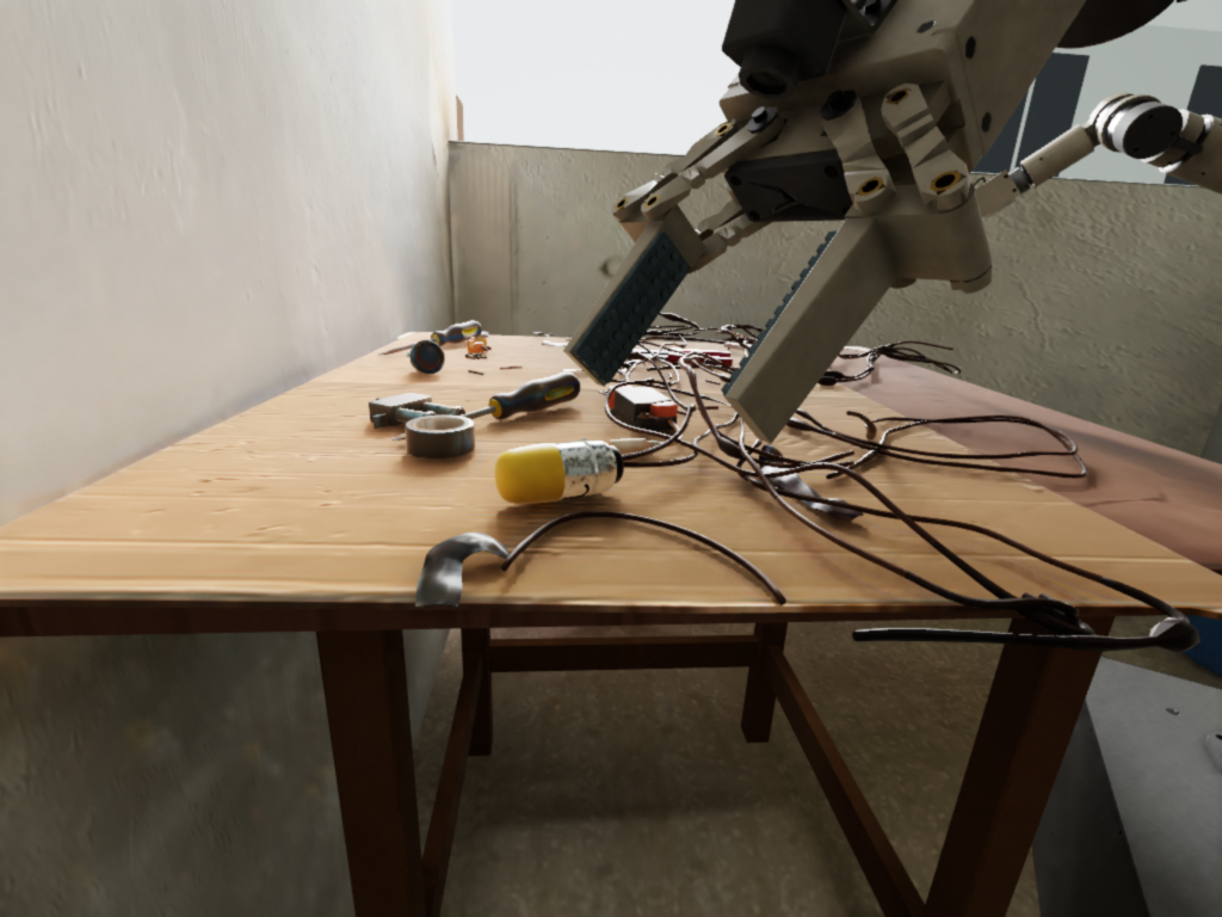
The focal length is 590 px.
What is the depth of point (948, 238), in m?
0.140
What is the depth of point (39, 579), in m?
0.220
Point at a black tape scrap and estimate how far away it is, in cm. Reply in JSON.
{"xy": [442, 589], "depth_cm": 21.8}
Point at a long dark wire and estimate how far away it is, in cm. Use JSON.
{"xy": [936, 543], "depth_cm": 23.9}
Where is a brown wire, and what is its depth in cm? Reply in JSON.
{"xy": [705, 541], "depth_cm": 26.4}
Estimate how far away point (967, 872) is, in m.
0.485
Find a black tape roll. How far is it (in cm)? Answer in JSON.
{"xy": [457, 437], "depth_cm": 36.0}
